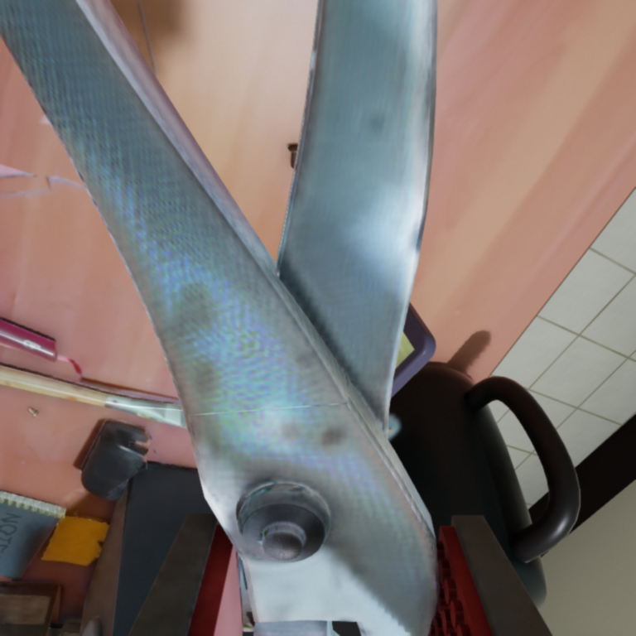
distance camera to the paint brush @ (158, 412) ... 40.4 cm.
camera-to-silver pliers @ (320, 523) distance ... 7.1 cm.
the yellow sticky note @ (78, 536) observed depth ... 47.4 cm.
pixel (44, 595) vs pixel (551, 473) nearer ... Pixel (551, 473).
pixel (128, 207) camera range ... 5.6 cm.
pixel (416, 329) compared to pixel (266, 584), nearer ... Pixel (266, 584).
sensor-to-pixel (456, 623) distance ... 7.3 cm.
pixel (601, 120) distance from viewpoint ... 33.9 cm.
